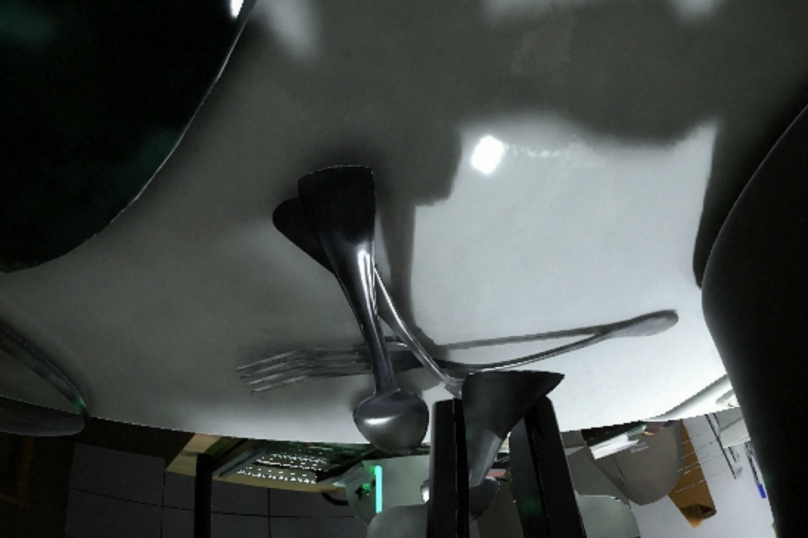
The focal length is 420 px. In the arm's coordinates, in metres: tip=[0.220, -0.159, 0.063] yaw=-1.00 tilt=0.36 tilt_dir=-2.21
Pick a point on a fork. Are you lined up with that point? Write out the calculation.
Fork: at (244, 367)
Going straight down, the gripper lands at: (455, 271)
Error right in the picture ~ -0.079 m
Error up in the picture ~ -0.035 m
Picture right, in the arm's axes = (cos(yaw), sin(yaw)) = (cos(-1.00), sin(-1.00)) = (0.540, -0.841)
Picture up, in the arm's axes = (-sin(yaw), cos(yaw)) = (0.841, 0.540)
Move = error right * picture right + error up * picture up = -0.079 * (0.540, -0.841) + (-0.035) * (0.841, 0.540) = (-0.072, 0.048) m
Target = tip + move = (0.220, -0.159) + (-0.072, 0.048) = (0.148, -0.111) m
Distance to move = sqrt((-0.072)**2 + 0.048**2) = 0.087 m
Lined up (within 0.02 m)? 0.087 >= 0.02, so no
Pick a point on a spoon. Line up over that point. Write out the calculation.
Spoon: at (338, 201)
Going straight down, the gripper lands at: (455, 271)
Error right in the picture ~ -0.028 m
Error up in the picture ~ 0.037 m
Picture right, in the arm's axes = (cos(yaw), sin(yaw)) = (cos(-1.00), sin(-1.00)) = (0.540, -0.841)
Picture up, in the arm's axes = (-sin(yaw), cos(yaw)) = (0.841, 0.540)
Move = error right * picture right + error up * picture up = -0.028 * (0.540, -0.841) + 0.037 * (0.841, 0.540) = (0.016, 0.044) m
Target = tip + move = (0.220, -0.159) + (0.016, 0.044) = (0.236, -0.115) m
Distance to move = sqrt(0.016**2 + 0.044**2) = 0.047 m
Lined up already (within 0.02 m)? 0.047 >= 0.02, so no
